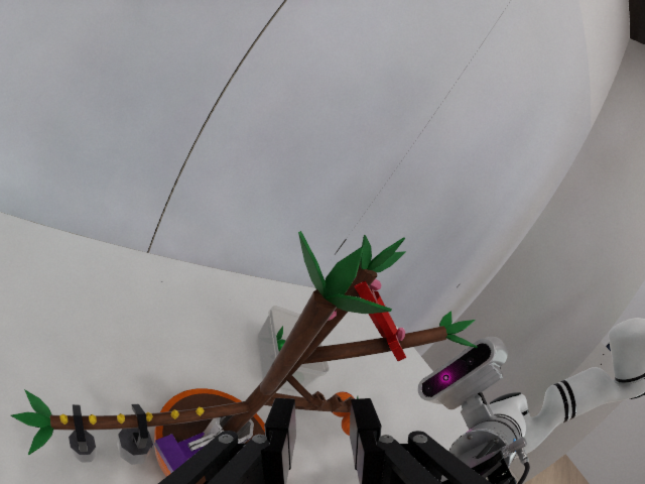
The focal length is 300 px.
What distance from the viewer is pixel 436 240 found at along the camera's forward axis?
3.014 feet

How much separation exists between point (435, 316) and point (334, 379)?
40.61 inches

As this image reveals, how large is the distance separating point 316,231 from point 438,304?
896 mm

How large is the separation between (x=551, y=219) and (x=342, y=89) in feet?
4.99

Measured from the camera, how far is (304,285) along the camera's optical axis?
73.3 centimetres

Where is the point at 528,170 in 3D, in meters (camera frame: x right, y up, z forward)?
(0.835, 0.288, 0.995)

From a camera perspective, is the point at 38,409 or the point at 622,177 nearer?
the point at 38,409

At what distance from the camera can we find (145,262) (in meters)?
0.45

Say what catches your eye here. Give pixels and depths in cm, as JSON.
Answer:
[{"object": "tree", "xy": [198, 409], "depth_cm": 18.0}, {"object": "spreader", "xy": [381, 319], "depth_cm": 18.6}, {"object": "big weight", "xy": [139, 451], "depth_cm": 15.9}]

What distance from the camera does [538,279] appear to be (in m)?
1.33

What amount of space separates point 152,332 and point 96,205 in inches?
8.66

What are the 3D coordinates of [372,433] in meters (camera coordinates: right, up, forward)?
(0.015, -0.057, 0.077)

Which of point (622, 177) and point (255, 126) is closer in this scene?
point (255, 126)

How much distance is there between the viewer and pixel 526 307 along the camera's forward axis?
1.34 meters

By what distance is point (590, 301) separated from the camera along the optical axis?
108.5 cm

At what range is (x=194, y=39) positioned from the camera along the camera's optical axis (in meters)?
0.31

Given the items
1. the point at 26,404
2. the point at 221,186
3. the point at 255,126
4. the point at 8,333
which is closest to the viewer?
the point at 26,404

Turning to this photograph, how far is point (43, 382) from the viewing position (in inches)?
7.37
